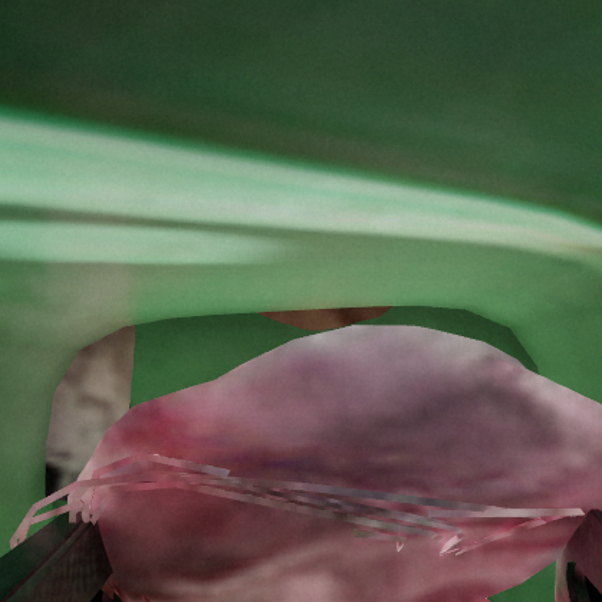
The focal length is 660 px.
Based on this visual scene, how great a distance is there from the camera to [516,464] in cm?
7.1

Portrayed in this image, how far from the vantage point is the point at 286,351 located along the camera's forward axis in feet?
0.24

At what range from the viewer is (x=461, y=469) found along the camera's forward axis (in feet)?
0.23

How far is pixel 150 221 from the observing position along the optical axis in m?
0.07

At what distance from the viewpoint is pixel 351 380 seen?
7.1cm

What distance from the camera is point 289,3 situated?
30 millimetres

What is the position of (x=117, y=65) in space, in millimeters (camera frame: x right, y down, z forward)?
(-9, -12, 35)

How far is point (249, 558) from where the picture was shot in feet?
0.27

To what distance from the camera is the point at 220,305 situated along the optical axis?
15.1cm

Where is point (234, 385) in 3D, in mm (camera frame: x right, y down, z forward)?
(-7, 10, 75)

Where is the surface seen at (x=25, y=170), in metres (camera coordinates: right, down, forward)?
(-0.021, -0.010, 0.052)

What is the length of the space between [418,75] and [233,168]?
0.02 m

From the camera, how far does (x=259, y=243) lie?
0.08 metres
